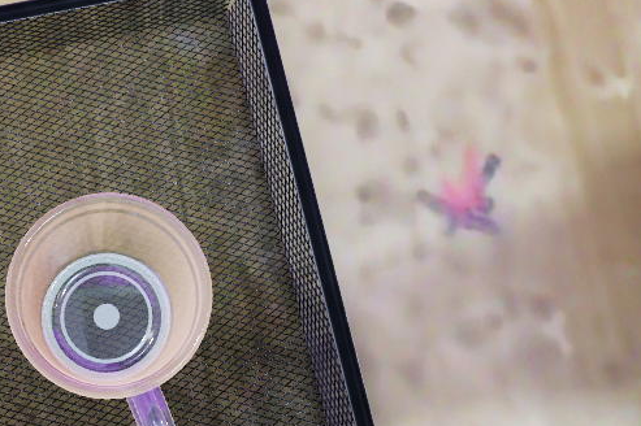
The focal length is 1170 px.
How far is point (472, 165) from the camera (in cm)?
52.3
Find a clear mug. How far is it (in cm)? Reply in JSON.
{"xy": [108, 264], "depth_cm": 49.2}
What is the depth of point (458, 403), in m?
0.502
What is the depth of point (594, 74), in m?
0.535
